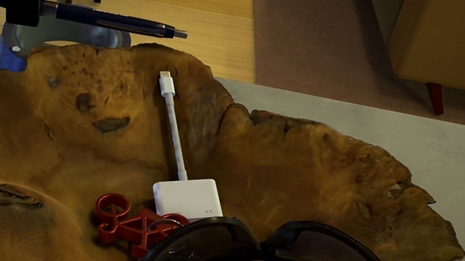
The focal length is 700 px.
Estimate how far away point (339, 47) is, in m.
2.116
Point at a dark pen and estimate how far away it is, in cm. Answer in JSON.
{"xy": [82, 15], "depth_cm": 47.1}
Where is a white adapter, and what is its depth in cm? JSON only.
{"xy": [195, 199], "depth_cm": 40.7}
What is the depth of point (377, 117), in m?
0.547
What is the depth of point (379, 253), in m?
0.388
